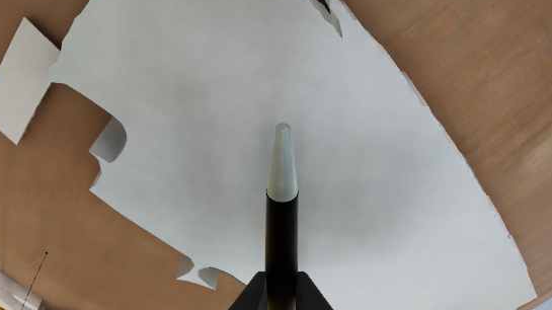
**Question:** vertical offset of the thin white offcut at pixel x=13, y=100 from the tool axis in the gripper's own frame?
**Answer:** 65 mm up

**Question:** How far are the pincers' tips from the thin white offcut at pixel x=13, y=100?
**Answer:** around 143 mm

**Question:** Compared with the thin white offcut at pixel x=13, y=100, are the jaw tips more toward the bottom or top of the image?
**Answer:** bottom

